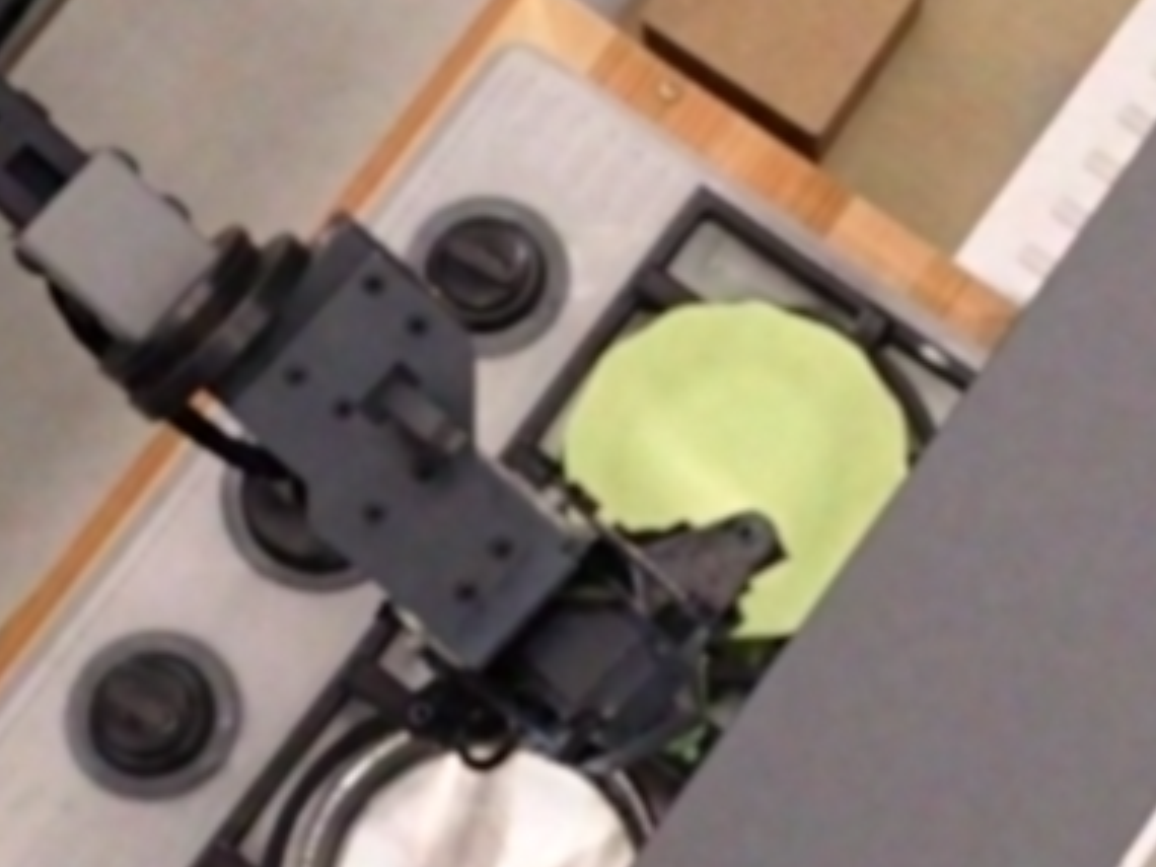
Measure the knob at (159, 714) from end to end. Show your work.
True size ≈ 3.6 cm
Edge pixels: (85, 714), (215, 714)
Size in pixels = 215 - 85 = 130 px
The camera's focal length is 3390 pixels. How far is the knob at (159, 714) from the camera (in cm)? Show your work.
Distance = focal length * true size / size in pixels = 3390 * 3.6 / 130 = 93.9 cm
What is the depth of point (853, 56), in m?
1.084
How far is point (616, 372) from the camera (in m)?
0.961
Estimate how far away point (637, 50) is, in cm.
102.7
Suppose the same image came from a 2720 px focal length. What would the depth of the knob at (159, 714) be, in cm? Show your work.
Distance = focal length * true size / size in pixels = 2720 * 3.6 / 130 = 75.3 cm
